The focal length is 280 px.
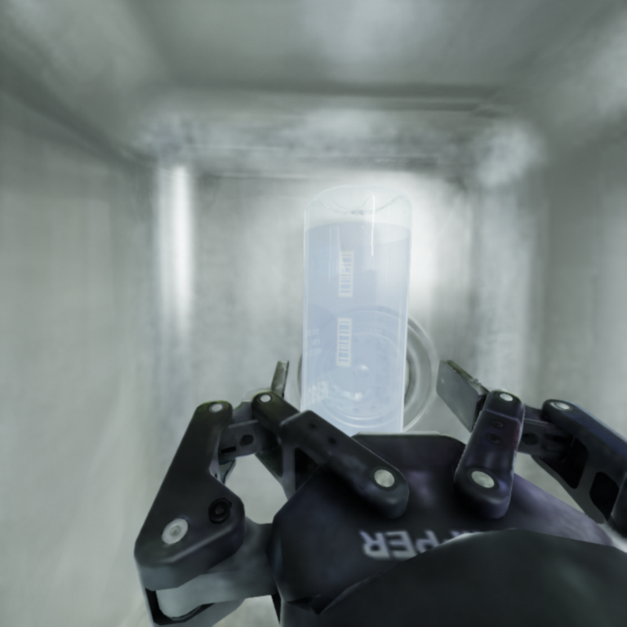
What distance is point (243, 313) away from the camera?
22.4cm

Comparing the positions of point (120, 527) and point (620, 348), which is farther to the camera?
point (120, 527)

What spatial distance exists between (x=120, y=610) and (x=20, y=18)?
32.2 cm

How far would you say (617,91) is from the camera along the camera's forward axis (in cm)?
14.3

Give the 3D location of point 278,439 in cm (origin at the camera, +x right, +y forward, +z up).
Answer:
(-1.5, 11.6, -5.3)

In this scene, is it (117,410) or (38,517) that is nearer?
(38,517)

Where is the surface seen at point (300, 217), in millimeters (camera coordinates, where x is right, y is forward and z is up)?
(-10, 220, 77)

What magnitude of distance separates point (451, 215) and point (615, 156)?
0.091 metres

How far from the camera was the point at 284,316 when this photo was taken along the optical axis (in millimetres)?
226

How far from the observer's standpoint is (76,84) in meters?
0.138

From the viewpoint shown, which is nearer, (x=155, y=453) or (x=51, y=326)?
(x=51, y=326)

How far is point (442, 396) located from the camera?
15.3 centimetres

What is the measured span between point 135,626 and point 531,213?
1.347 ft

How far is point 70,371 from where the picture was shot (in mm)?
141

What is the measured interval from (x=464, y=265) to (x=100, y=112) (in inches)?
10.44

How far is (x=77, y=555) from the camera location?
146 mm

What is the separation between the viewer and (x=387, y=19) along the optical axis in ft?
0.426

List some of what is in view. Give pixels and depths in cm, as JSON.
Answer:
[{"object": "clear water bottle", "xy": [339, 260], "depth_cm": 15.7}]
